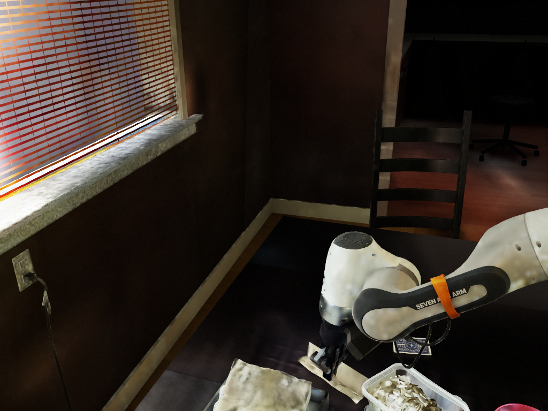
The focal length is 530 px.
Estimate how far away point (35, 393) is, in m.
1.582
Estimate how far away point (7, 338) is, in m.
1.448
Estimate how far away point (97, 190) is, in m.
1.742
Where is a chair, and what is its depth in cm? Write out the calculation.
Location: (386, 132)
Opposite edges: (373, 165), (466, 174)
Span in pixels = √((466 - 373)² + (174 - 165)²) = 93 px
True span ≈ 39.0 cm
Depth = focal length · true span / span in pixels = 530 · 39.0 / 93 = 222.3 cm
